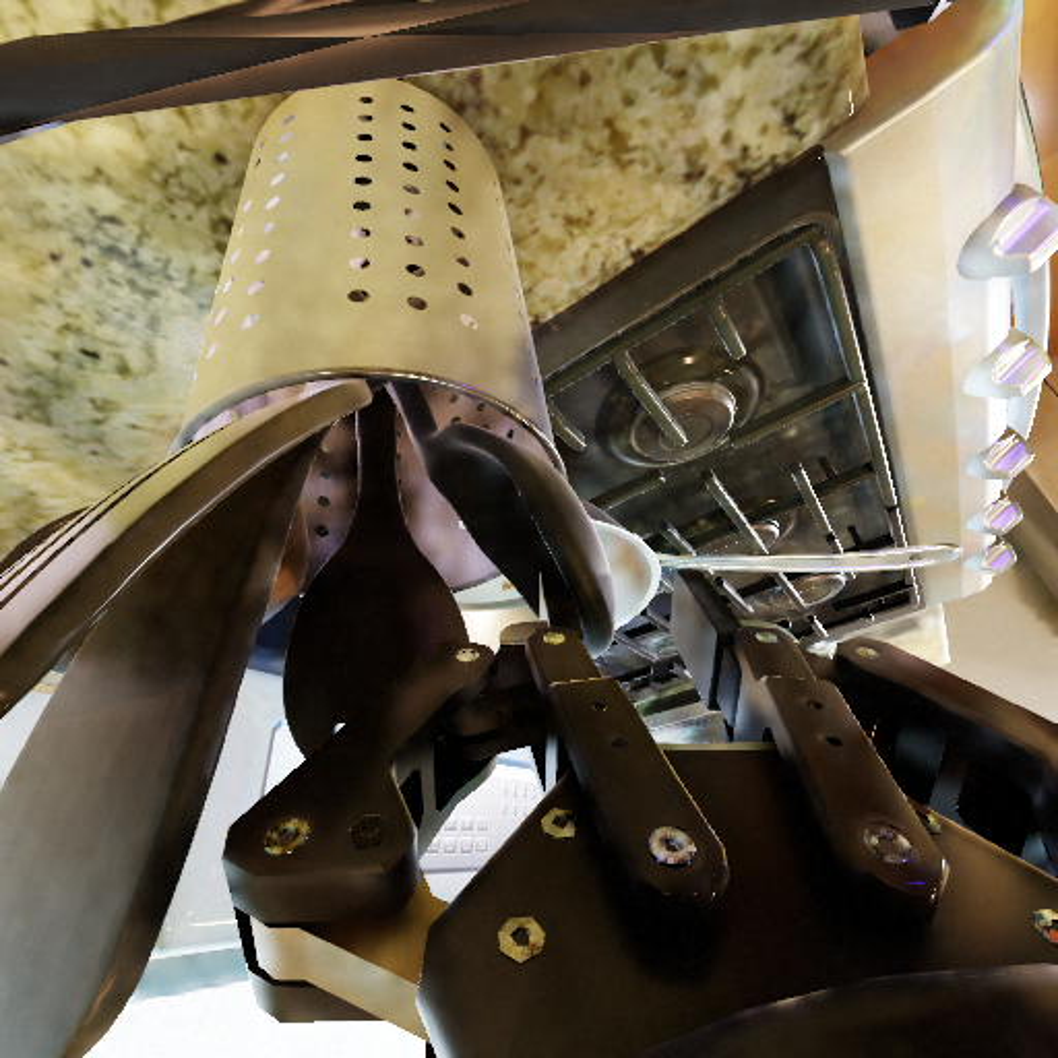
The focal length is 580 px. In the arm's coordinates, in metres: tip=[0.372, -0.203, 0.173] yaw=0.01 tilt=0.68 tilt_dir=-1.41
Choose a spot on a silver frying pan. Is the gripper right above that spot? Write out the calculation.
Silver frying pan: pixel (631, 556)
Where the gripper would land: (522, 203)
Error right in the image ≈ 0.091 m
Error up in the image ≈ -0.272 m
Image right, in the arm's axes = (cos(yaw), sin(yaw)) = (cos(0.01), sin(0.01)) = (1.000, 0.010)
Image up, in the arm's axes = (-sin(yaw), cos(yaw)) = (-0.010, 1.000)
Move = error right · image right + error up · image up = 0.091 · (1.000, 0.010) + (-0.272) · (-0.010, 1.000) = (0.094, -0.271) m
Goal = tip + move = (0.372, -0.203) + (0.094, -0.271) = (0.466, -0.474) m
Distance to move = √(0.094² + (-0.271)²) = 0.287 m
Lined up (within 0.02 m)? 0.287 ≥ 0.02, so no
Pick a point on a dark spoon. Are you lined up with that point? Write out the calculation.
Dark spoon: pixel (480, 490)
Where the gripper would land: (522, 203)
Error right in the image ≈ -0.036 m
Error up in the image ≈ -0.012 m
Image right, in the arm's axes = (cos(yaw), sin(yaw)) = (cos(0.01), sin(0.01)) = (1.000, 0.010)
Image up, in the arm's axes = (-sin(yaw), cos(yaw)) = (-0.010, 1.000)
Move = error right · image right + error up · image up = -0.036 · (1.000, 0.010) + (-0.012) · (-0.010, 1.000) = (-0.036, -0.012) m
Goal = tip + move = (0.372, -0.203) + (-0.036, -0.012) = (0.336, -0.215) m
Distance to move = √((-0.036)² + (-0.012)²) = 0.038 m
Lined up (within 0.02 m)? 0.038 ≥ 0.02, so no
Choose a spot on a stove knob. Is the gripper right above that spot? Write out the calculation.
Stove knob: pixel (1017, 228)
Where the gripper would land: (522, 203)
Error right in the image ≈ 0.269 m
Error up in the image ≈ -0.016 m
Image right, in the arm's axes = (cos(yaw), sin(yaw)) = (cos(0.01), sin(0.01)) = (1.000, 0.010)
Image up, in the arm's axes = (-sin(yaw), cos(yaw)) = (-0.010, 1.000)
Move = error right · image right + error up · image up = 0.269 · (1.000, 0.010) + (-0.016) · (-0.010, 1.000) = (0.269, -0.013) m
Goal = tip + move = (0.372, -0.203) + (0.269, -0.013) = (0.641, -0.216) m
Distance to move = √(0.269² + (-0.013)²) = 0.269 m
Lined up (within 0.02 m)? 0.269 ≥ 0.02, so no
